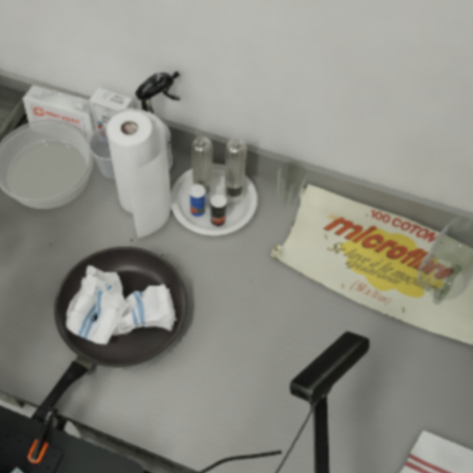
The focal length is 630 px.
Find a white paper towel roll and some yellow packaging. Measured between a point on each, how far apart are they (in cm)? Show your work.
White paper towel roll: pixel (135, 127), depth ~ 147.4 cm
Yellow packaging: pixel (369, 260), depth ~ 159.3 cm
Difference in the image plane ~ 65.8 cm
Depth difference = 159.3 - 147.4 = 11.9 cm
Distance = sqrt(difference in the image plane**2 + depth difference**2) = sqrt(65.8**2 + 11.9**2) = 66.9 cm
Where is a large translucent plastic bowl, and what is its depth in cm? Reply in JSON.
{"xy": [37, 155], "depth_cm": 174.7}
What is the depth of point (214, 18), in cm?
135.3
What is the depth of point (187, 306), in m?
1.54
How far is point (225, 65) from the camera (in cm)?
145.6
